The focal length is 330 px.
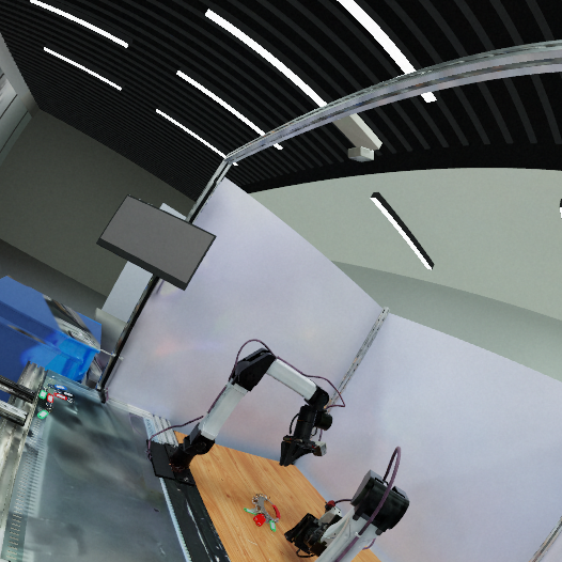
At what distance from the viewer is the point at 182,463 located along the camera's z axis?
848mm

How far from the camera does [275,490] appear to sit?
42.27 inches

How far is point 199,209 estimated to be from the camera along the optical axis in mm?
1107

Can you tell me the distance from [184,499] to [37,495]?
419 millimetres

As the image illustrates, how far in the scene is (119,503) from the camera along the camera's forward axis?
55.2 cm

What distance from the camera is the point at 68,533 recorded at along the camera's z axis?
378mm

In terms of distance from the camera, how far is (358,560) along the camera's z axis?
2.686 ft

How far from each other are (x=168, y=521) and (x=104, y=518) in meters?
0.175

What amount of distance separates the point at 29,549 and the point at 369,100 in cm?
98.7

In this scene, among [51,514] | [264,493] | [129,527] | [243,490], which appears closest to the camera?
[51,514]

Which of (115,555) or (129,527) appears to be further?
(129,527)

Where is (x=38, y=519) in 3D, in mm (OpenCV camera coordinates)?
(-441, 429, 358)

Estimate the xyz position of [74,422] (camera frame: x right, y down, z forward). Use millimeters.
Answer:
(-594, 395, 738)

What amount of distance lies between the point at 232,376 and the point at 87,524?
59.0 cm

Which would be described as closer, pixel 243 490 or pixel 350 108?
pixel 350 108

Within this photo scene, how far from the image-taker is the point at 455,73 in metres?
0.350

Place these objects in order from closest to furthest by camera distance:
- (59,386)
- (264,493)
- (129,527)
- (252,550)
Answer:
(129,527)
(252,550)
(59,386)
(264,493)

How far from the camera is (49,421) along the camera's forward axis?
662 millimetres

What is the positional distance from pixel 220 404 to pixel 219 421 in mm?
56

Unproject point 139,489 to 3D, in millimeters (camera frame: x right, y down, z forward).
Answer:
(-354, 526, 648)

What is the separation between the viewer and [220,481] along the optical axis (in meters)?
0.934

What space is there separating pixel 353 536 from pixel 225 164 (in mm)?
1162
